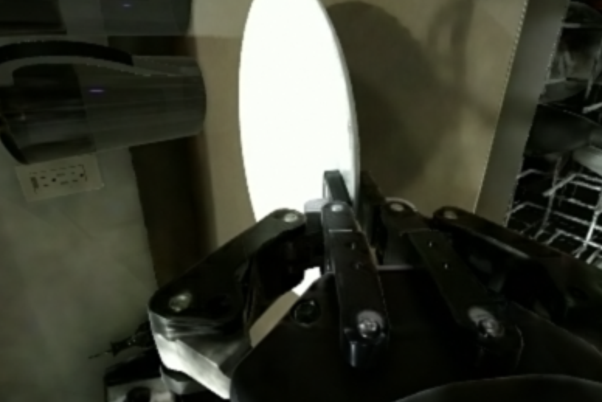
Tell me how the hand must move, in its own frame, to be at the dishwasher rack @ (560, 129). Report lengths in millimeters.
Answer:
right 284, down 31, forward 197
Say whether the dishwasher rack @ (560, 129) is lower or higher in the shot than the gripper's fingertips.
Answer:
Higher.
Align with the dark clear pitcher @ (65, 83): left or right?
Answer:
left
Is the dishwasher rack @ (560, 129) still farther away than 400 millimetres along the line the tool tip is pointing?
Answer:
Nope.
